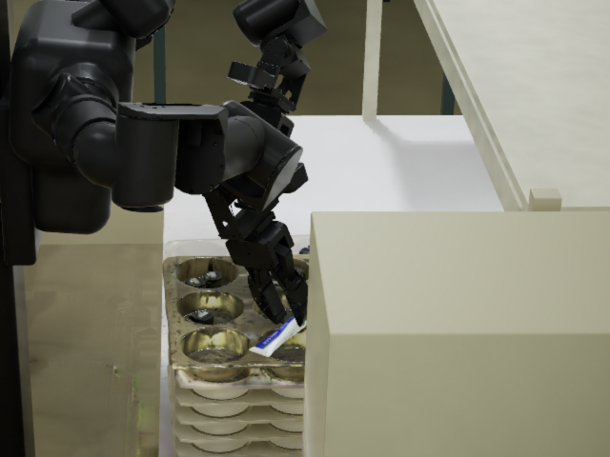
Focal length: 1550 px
- Determine whether the spot at pixel column 119, row 28 is located at a distance greater than 1 metre from the camera. (Y/N)
- Y
- Determine whether the spot at pixel column 279, row 362 is located at a distance greater than 3 metres from the camera. (Y/N)
- N
- What distance separates the spot at pixel column 111, row 80 from the spot at pixel column 119, row 28 (m)?
- ~0.12 metres
